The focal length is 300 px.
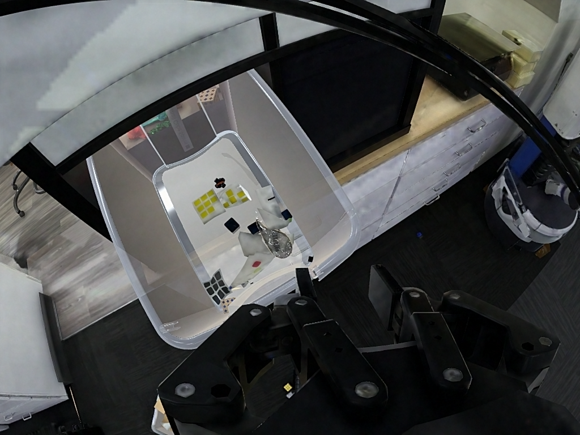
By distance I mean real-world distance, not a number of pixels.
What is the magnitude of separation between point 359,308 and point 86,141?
134.7cm

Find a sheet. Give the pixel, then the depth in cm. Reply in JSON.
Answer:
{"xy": [255, 268], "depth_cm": 56.9}

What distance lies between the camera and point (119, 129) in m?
0.33

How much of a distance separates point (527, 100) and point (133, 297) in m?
2.53

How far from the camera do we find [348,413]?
62mm

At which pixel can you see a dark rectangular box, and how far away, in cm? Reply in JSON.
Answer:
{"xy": [490, 42], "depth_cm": 72.5}

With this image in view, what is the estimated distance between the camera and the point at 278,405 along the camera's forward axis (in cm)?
120.7

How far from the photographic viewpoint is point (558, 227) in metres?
1.06

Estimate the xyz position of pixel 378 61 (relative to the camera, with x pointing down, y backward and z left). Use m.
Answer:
(-0.304, -0.509, -0.172)

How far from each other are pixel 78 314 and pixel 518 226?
2.56 metres

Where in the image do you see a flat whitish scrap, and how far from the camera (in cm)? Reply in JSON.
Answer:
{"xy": [271, 207], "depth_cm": 64.8}

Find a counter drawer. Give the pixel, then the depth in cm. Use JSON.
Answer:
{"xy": [487, 113], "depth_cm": 92.5}

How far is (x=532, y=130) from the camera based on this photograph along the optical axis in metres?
0.07

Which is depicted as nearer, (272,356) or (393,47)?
(272,356)

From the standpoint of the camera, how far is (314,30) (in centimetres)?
36.9

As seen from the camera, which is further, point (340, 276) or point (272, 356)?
point (340, 276)

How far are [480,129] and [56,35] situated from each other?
131.1 centimetres

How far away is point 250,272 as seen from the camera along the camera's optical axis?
572 mm

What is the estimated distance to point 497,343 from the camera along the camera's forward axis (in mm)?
96

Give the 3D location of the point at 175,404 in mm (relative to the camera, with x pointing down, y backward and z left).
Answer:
(48, -63, 30)

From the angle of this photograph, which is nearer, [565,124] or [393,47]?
[393,47]
